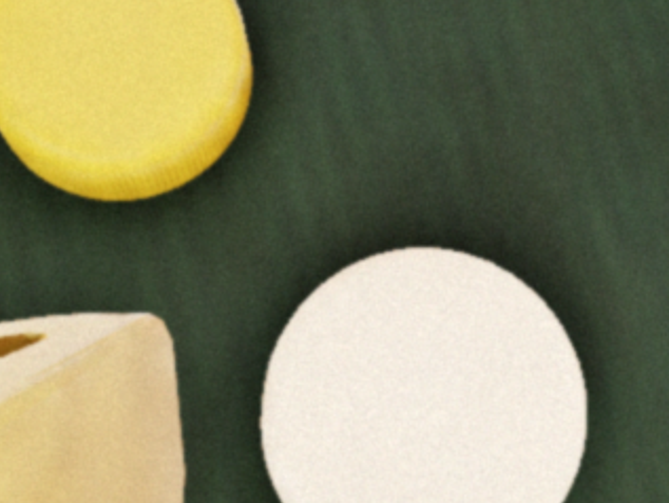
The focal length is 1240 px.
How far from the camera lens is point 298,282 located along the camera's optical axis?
5.74 inches

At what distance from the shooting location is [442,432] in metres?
0.128

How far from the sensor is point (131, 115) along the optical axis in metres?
0.137

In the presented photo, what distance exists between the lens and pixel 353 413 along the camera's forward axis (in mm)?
128

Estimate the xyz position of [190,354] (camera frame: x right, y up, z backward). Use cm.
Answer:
(-1.6, -1.2, -14.4)

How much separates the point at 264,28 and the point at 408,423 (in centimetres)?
5.4

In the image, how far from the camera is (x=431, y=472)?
127 mm

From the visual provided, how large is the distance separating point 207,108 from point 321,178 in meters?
0.018

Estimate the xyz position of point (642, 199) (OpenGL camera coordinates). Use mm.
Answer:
(38, 6, -149)

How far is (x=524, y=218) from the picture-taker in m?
0.148

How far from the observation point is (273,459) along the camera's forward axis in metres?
0.128

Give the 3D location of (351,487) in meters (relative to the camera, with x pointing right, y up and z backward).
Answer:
(0.002, -0.024, -0.127)

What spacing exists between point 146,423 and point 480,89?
93mm

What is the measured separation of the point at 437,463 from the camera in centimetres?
12.8

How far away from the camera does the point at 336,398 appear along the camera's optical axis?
0.423ft
